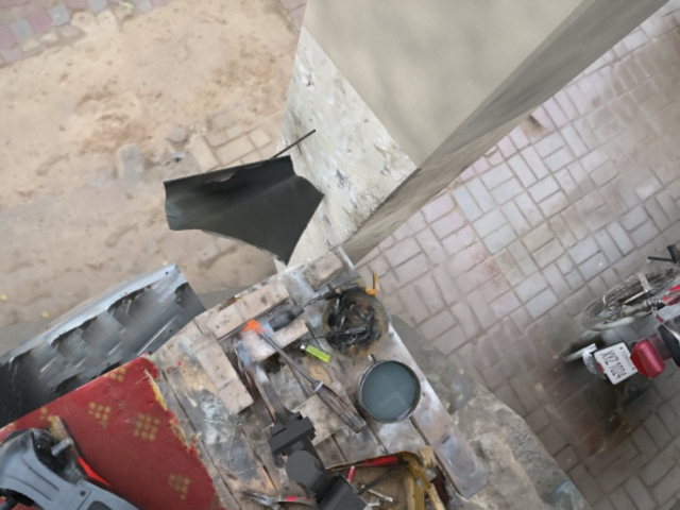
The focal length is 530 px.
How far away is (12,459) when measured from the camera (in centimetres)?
112.8

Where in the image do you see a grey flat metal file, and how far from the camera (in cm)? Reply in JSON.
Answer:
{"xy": [273, 401], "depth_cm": 119.4}

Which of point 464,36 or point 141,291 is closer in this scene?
point 464,36

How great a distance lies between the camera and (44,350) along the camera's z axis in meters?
1.522

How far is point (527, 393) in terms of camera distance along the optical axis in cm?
272.8

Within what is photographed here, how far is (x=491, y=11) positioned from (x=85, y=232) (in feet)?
7.892

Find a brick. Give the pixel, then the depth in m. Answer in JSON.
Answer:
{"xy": [256, 302], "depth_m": 1.272}

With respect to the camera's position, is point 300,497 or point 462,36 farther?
point 300,497

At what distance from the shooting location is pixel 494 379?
271.3cm

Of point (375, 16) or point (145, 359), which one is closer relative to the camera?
point (375, 16)

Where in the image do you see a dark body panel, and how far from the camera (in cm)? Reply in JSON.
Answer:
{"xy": [237, 213], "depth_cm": 124.3}

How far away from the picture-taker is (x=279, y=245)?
1.336m

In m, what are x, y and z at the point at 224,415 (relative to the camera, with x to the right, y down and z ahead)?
(-0.285, 0.398, 1.303)

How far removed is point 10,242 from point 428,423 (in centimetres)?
213.3

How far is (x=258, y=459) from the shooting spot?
129.8cm

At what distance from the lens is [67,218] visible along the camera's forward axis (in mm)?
2526

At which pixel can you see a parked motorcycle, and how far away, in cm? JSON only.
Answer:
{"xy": [627, 363], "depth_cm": 224.3}

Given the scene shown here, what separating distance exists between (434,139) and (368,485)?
0.922m

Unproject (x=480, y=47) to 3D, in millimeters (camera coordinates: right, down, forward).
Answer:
(162, -239, 605)

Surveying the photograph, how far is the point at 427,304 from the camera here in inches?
107.82

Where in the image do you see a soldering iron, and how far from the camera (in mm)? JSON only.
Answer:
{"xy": [347, 412], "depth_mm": 1258}

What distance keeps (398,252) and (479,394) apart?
0.849 meters
